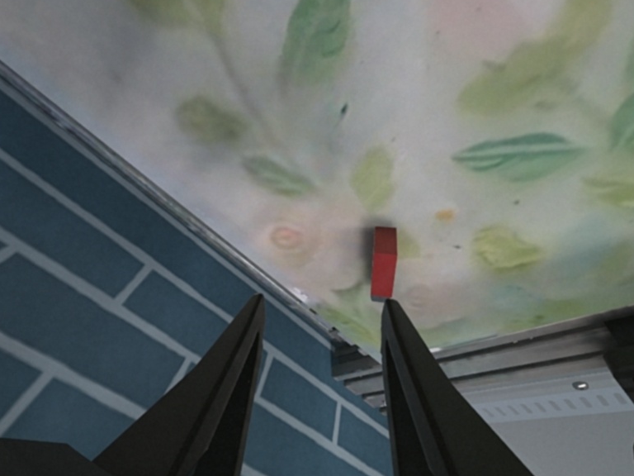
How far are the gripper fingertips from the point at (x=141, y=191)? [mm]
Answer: approximately 208 mm
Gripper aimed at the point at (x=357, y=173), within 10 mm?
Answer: no
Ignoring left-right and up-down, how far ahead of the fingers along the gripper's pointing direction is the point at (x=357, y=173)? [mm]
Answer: approximately 69 mm
